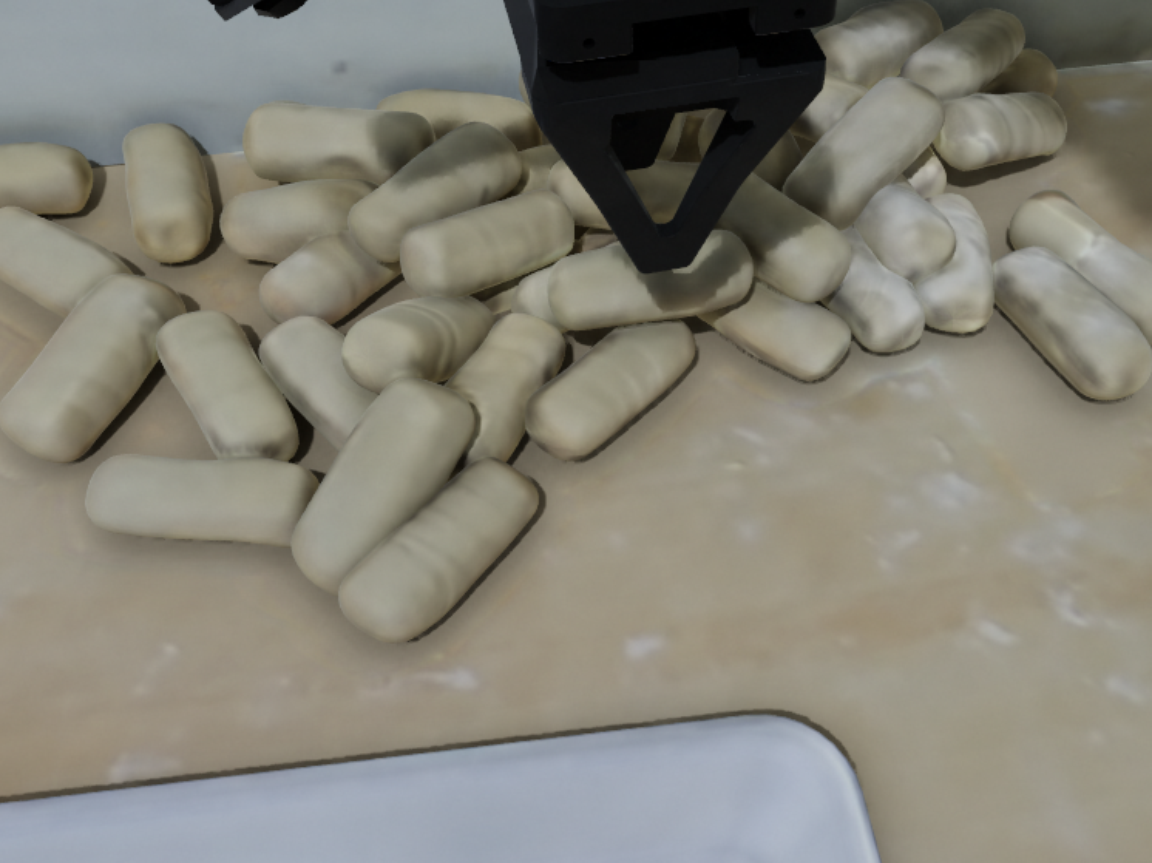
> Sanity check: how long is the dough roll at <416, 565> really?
6.5 centimetres
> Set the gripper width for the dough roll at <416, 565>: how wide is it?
2.6 centimetres
